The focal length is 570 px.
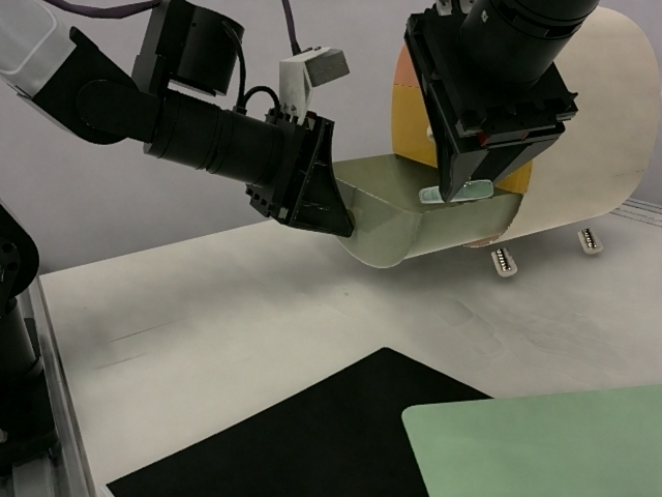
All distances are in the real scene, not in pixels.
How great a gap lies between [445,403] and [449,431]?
3.0 centimetres

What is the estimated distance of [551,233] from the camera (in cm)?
69.1

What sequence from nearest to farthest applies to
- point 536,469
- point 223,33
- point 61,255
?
point 536,469
point 223,33
point 61,255

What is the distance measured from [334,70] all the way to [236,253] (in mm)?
286

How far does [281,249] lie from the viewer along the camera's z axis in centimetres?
69.8

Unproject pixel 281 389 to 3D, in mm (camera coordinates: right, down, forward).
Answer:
(-37, 107, 433)

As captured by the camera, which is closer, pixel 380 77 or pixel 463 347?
pixel 463 347

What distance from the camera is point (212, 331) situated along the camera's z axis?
521 mm

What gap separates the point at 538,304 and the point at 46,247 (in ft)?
1.952

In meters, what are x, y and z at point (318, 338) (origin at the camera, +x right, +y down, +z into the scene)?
(-0.011, 0.078, 0.499)

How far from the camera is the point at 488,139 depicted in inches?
13.55

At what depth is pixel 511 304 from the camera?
533 mm

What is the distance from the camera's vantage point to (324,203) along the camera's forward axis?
21.13 inches

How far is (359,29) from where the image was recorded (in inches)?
33.92

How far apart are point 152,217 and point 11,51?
432mm

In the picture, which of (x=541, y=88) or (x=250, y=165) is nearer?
(x=541, y=88)

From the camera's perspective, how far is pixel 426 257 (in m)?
0.648
